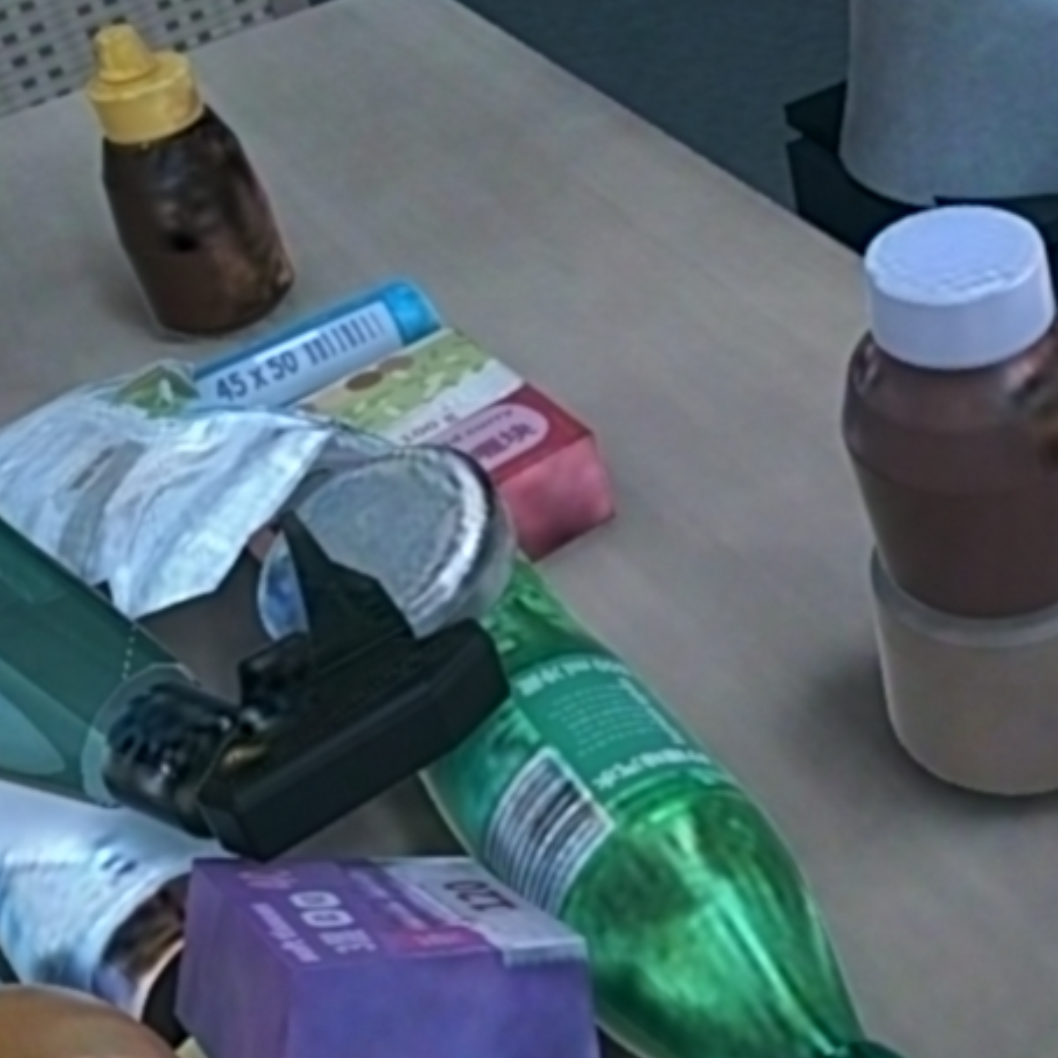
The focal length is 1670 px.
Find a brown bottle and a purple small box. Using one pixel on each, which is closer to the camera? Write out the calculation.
Brown bottle: pixel (1045, 586), depth: about 38.9 cm
Purple small box: pixel (290, 965), depth: about 31.8 cm
Depths: 31.8 < 38.9
Answer: purple small box
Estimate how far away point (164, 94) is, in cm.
64.5
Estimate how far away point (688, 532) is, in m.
0.536
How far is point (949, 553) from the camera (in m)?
0.382
